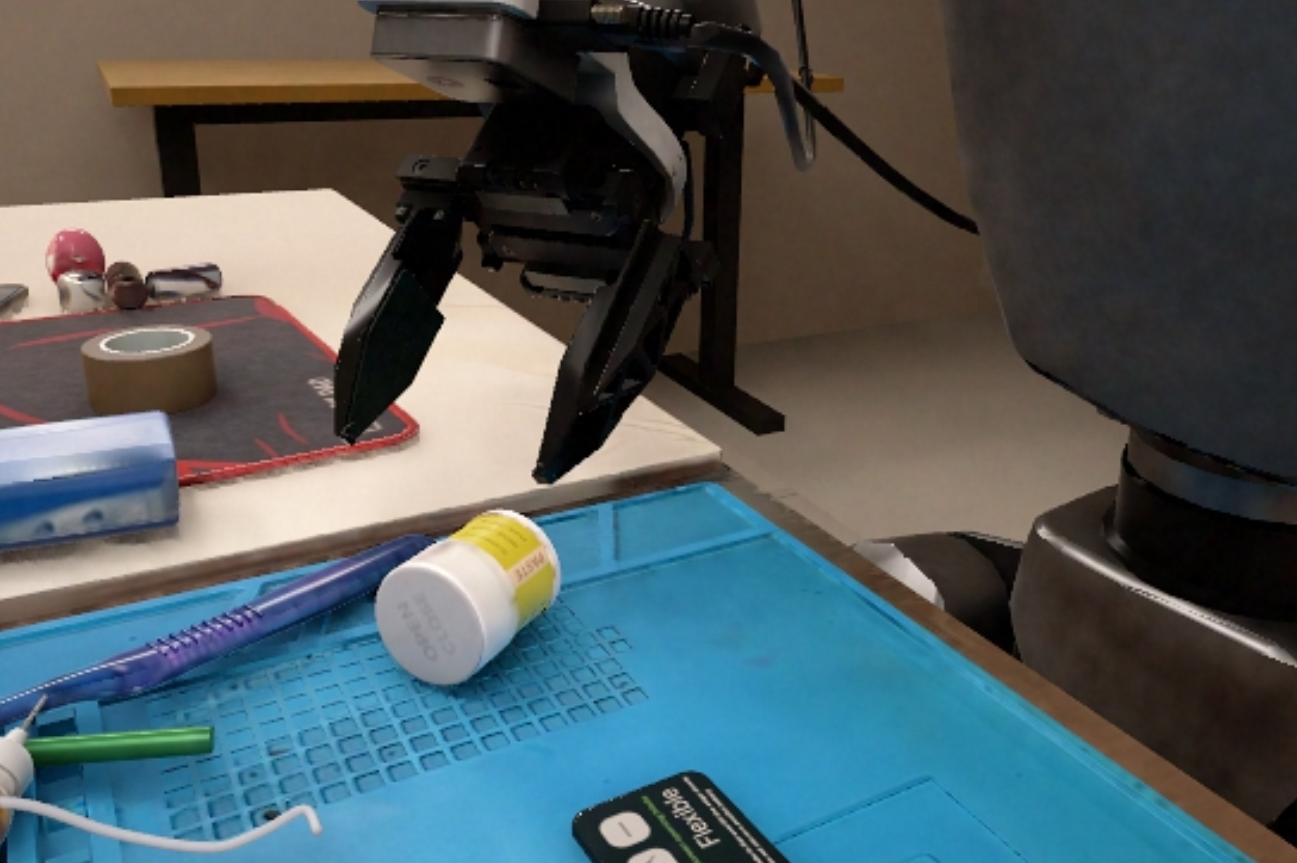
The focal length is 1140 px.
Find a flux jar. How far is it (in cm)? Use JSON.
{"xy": [504, 539], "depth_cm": 31.6}
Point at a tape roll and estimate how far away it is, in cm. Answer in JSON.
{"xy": [182, 356], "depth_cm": 45.9}
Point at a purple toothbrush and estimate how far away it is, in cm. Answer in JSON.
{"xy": [196, 644], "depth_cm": 29.4}
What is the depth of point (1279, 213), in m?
0.281
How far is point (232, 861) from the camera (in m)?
0.243
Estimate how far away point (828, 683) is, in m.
0.312
